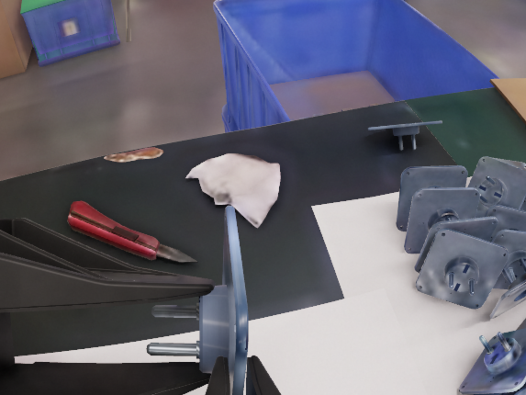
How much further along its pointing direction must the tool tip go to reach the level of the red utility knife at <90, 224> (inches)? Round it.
11 inches.
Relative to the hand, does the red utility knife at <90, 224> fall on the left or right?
Left.
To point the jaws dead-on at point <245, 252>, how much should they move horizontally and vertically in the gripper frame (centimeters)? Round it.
The alignment correction needed for point <245, 252> in gripper coordinates is 3 centimeters right and 4 centimeters down.
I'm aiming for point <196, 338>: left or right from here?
Left.
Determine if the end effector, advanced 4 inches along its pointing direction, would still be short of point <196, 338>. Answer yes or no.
Yes.
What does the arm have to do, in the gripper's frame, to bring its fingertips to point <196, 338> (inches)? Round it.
Left: 1 inch, then down: 4 inches, then forward: 8 inches.
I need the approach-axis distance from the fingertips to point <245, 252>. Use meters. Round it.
0.26 meters.
